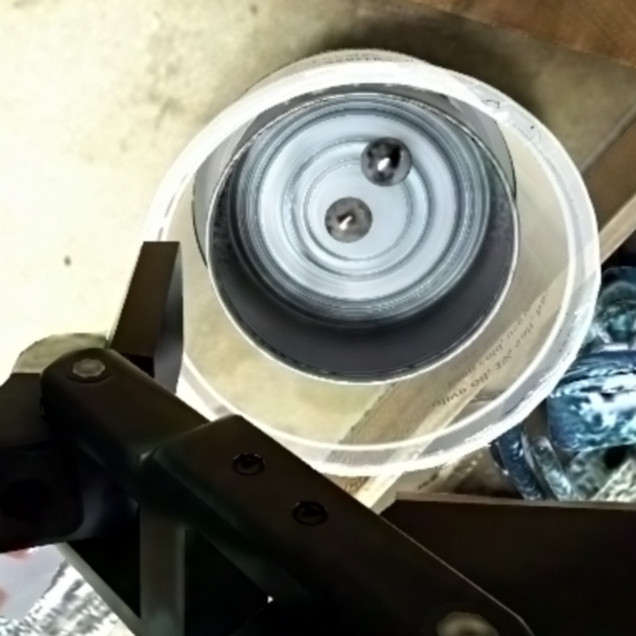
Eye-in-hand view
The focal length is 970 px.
**Question:** The point at column 453, row 34 is how far from the camera? Say it as you would aloud.
**Answer:** two hundred eighty-two millimetres

**Question:** What's the z-distance of the round metal container near column 290, row 312 from the camera? Say it as you would aloud.
**Answer:** three hundred ten millimetres

**Question:** How far is the point at column 55, row 443 from the round metal container near column 290, row 312? Say it as you would aloud.
**Answer:** two hundred millimetres

**Question:** How far does the point at column 207, row 531 lie from the point of view of this shot? Say it as you would aloud.
**Answer:** ninety-one millimetres

**Question:** Tell me how far into the scene the point at column 55, row 443 sits, measured from the camera. Say it as you would aloud.
**Answer:** one hundred twelve millimetres

**Question:** How far back from the lens is the point at column 162, row 335? Say it as you would aloud.
**Answer:** one hundred thirty-one millimetres

**Question:** From the point at column 437, row 490, how far is the point at column 207, row 531? Say it as you would aloud.
**Answer:** two hundred sixty-seven millimetres

